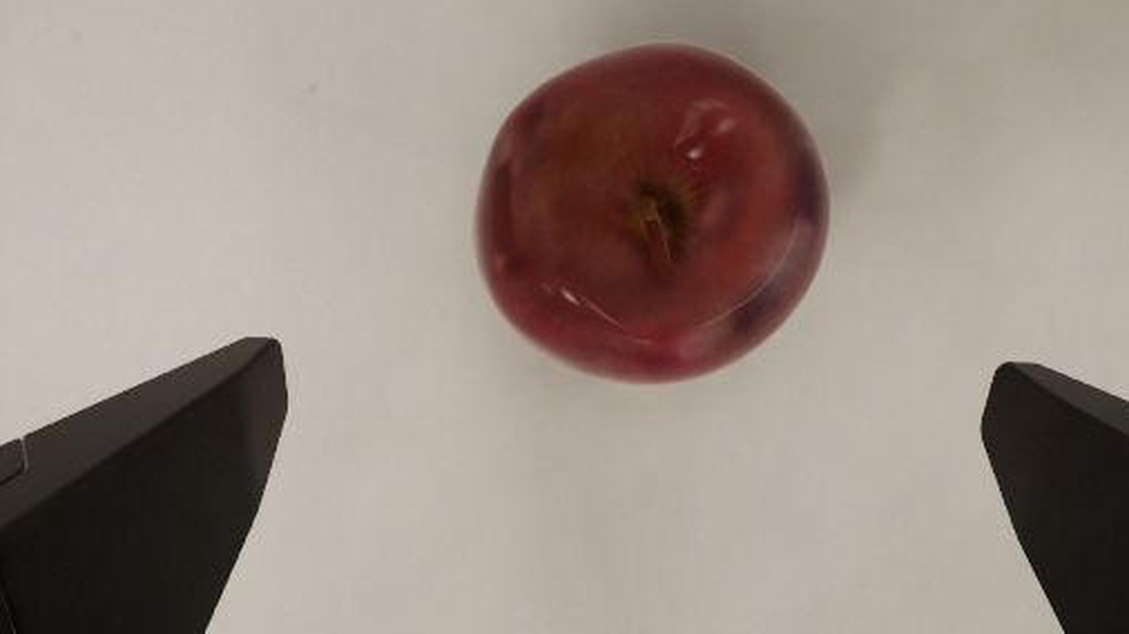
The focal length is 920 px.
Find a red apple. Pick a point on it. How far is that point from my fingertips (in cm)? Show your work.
Where the fingertips would meet: at (631, 390), depth ≈ 11.4 cm
Red apple: at (670, 173), depth ≈ 18.6 cm
Ahead = object depth − fingertip depth = 18.6 − 11.4 = 7.2 cm
Right of the fingertips ≈ 1.6 cm
Down from the fingertips ≈ -3.9 cm
Distance = √(ahead² + right² + down²) = √(7.2² + 1.6² + (-3.9)²) = 8.3 cm
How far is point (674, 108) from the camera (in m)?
0.18
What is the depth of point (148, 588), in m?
0.08
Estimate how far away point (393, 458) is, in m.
0.26
